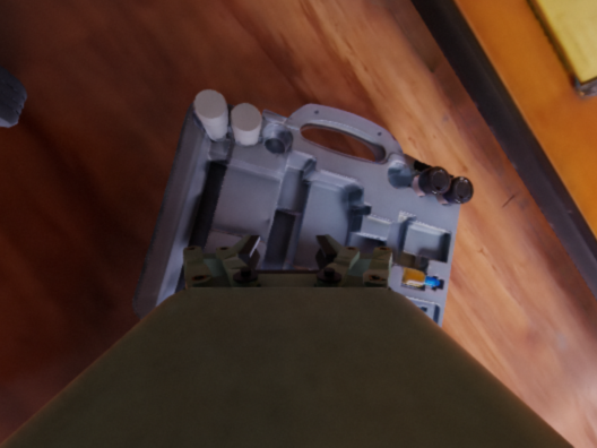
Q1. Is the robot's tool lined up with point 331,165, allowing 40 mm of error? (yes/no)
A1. No.

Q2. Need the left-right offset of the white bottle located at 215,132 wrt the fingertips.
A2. Left by 82 mm.

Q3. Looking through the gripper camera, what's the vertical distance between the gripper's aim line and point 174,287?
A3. Down by 68 mm.

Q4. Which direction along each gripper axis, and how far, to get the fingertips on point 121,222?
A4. Left by 230 mm / up by 3 mm / forward by 103 mm.

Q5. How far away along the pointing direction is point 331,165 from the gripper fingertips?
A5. 79 mm.

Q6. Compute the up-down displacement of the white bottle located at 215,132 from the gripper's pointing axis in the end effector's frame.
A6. Up by 112 mm.

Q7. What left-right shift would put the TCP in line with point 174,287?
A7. Left by 136 mm.

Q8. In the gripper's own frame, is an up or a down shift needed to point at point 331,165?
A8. Up.

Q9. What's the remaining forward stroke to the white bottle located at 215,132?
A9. 71 mm.

